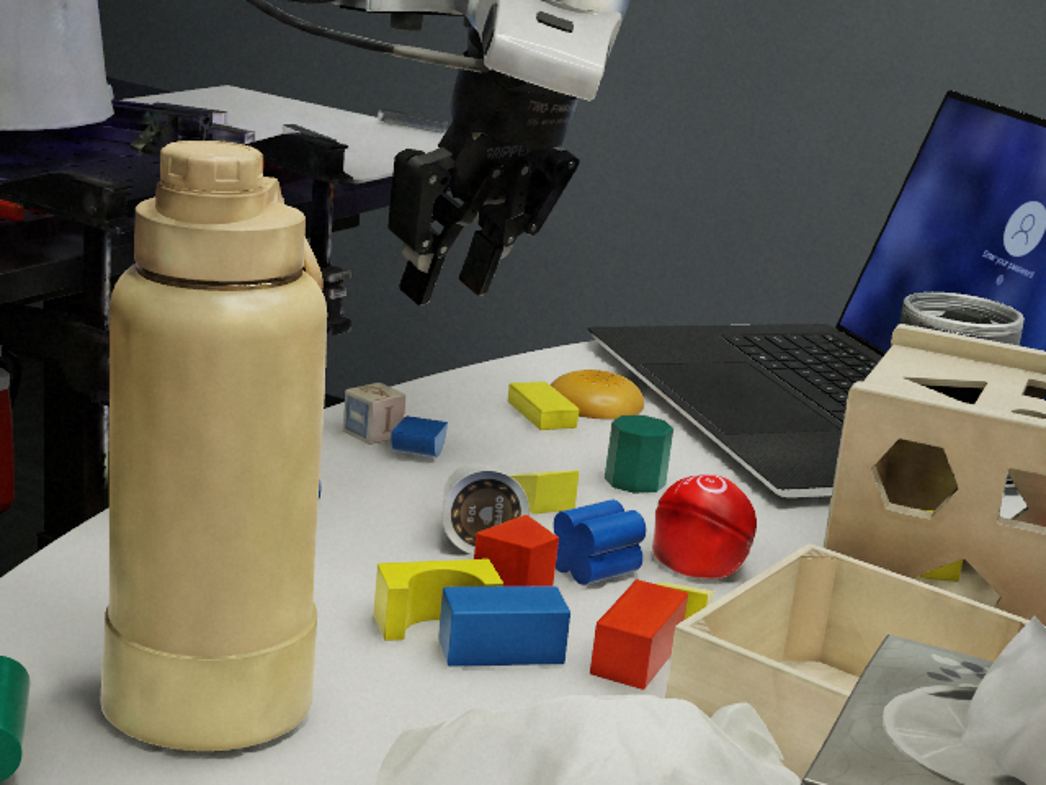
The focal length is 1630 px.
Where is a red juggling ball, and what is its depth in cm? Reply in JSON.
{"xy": [721, 542], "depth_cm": 91.5}
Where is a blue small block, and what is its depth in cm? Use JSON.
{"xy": [402, 439], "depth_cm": 105.4}
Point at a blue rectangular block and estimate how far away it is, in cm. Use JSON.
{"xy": [474, 610], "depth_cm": 79.8}
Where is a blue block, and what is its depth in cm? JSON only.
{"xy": [615, 535], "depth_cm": 90.0}
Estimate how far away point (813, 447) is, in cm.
111.0
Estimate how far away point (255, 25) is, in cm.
283.5
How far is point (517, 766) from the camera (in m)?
0.61
